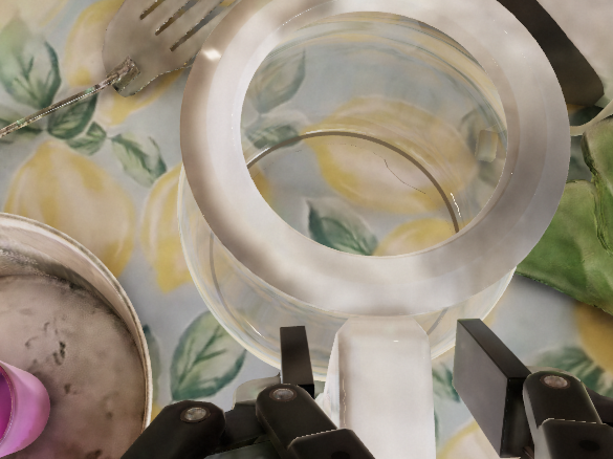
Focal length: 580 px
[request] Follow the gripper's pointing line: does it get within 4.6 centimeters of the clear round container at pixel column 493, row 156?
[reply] Nope
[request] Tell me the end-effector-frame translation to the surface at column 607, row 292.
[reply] The TCP reaches the surface at column 607, row 292 after a tool-frame translation of 13.1 centimeters to the right, 2.0 centimeters down and 10.5 centimeters forward.
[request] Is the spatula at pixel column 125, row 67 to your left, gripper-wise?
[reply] Yep
